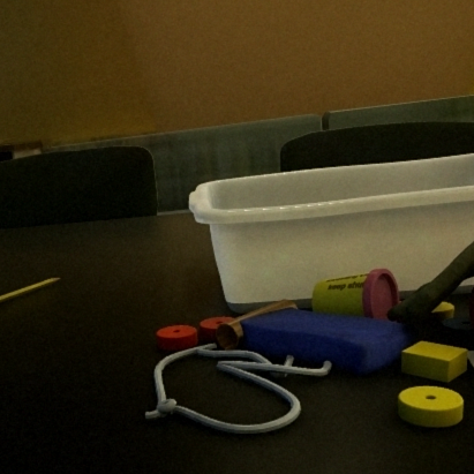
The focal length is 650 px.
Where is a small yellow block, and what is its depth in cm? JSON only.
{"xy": [415, 362], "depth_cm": 42.7}
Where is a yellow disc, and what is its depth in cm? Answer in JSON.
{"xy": [416, 412], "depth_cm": 36.1}
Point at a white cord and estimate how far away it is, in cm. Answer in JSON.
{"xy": [168, 408], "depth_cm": 40.4}
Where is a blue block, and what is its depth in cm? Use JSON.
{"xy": [359, 353], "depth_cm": 43.2}
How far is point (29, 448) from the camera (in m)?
0.391
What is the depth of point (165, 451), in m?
0.368
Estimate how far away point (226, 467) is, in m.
0.344
